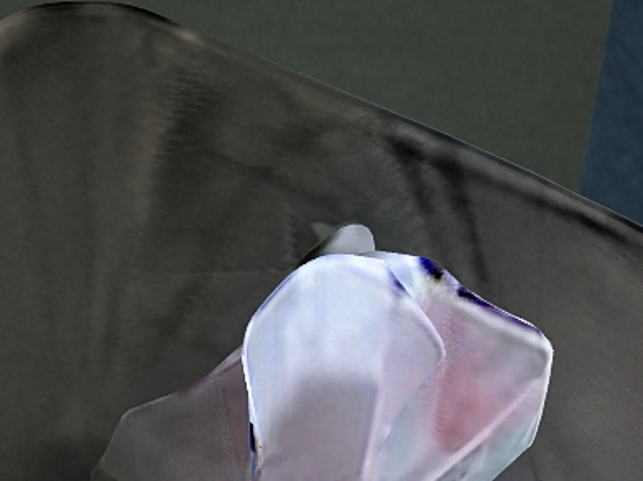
How far away does point column 277, row 465 sit from the point where this was shot?
A. 481 millimetres
B. 916 millimetres
C. 1746 millimetres
D. 252 millimetres
Answer: A
What's the depth of point column 316, row 460 in this frame?
A. 489 millimetres
B. 1036 millimetres
C. 4647 millimetres
D. 2194 millimetres
Answer: A
Say whether point column 214, row 478 is located less than 800 millimetres from the camera that shot this.
A. Yes
B. No
Answer: A
Guess how far point column 408, row 289 is from the lens.
A. 277 millimetres
B. 517 millimetres
C. 965 millimetres
Answer: B
What is the depth value of point column 109, row 453?
A. 789 millimetres
B. 313 millimetres
C. 497 millimetres
D. 1252 millimetres
Answer: C
